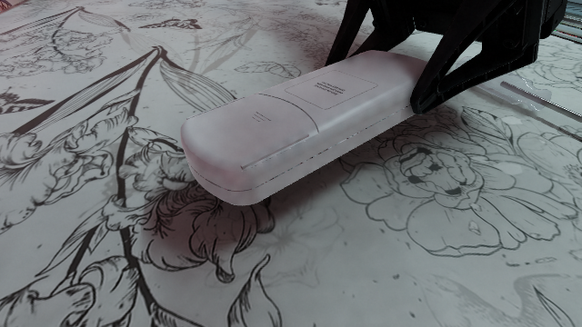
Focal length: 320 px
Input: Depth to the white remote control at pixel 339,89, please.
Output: Roughly 6.3 inches from the viewpoint.
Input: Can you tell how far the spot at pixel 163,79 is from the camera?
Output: I'd say 11.3 inches.
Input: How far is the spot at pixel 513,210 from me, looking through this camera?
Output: 5.8 inches, roughly.
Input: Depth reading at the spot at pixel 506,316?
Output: Roughly 4.3 inches from the viewpoint.
